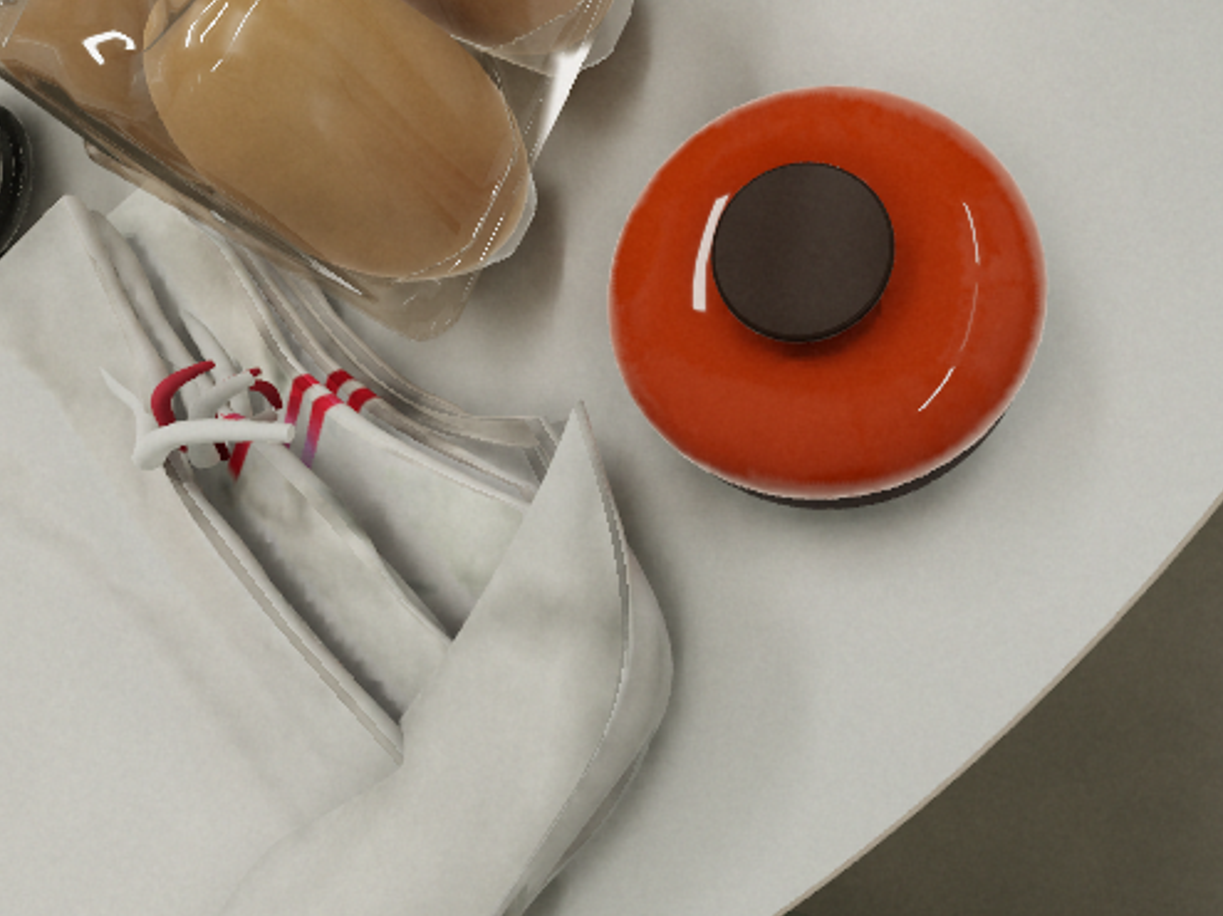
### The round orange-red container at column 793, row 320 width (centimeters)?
6.0 cm

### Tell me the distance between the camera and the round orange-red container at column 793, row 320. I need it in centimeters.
7.4 cm

